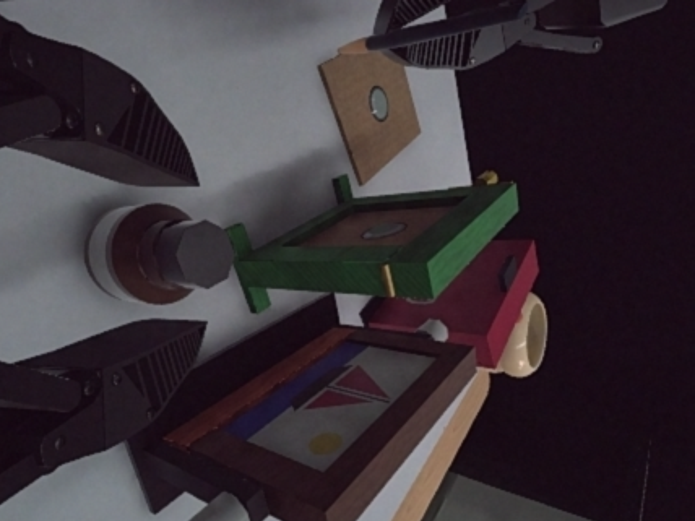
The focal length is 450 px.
Q1. how far to strafe and how far to raise or lower to aim at the round container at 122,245
(1) right 4.2 cm, then up 0.4 cm
(2) left 4.2 cm, then up 0.4 cm
A1. 2

Q2. Aligning with the brush. Lateral correction? Vertical correction?
(1) right 9.4 cm, then down 10.2 cm
(2) left 9.4 cm, then up 10.2 cm
(3) left 9.4 cm, then down 10.2 cm
(4) right 9.4 cm, then up 10.2 cm
A2. 4

Q3. How much more must the gripper move forward for its fingers to be level with the brush?
(1) 3.2 cm
(2) 9.9 cm
(3) 5.6 cm
(4) 17.3 cm
A3. 3

Q4. How far the fingers are from the wooden strip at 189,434?
(1) 17.8 cm
(2) 12.3 cm
A4. 2

Q5. How much more forward travel do the fingers need to be level with the stopper?
A5. 2.2 cm

Q6. What's the distance between the gripper's fingertips and the square wooden board at 356,101?
(1) 27.2 cm
(2) 14.2 cm
(3) 100.5 cm
(4) 52.3 cm
A6. 1

Q7. How much more forward travel do the fingers need to be level with the round container?
(1) 2.8 cm
(2) 0.7 cm
(3) 1.4 cm
A7. 1

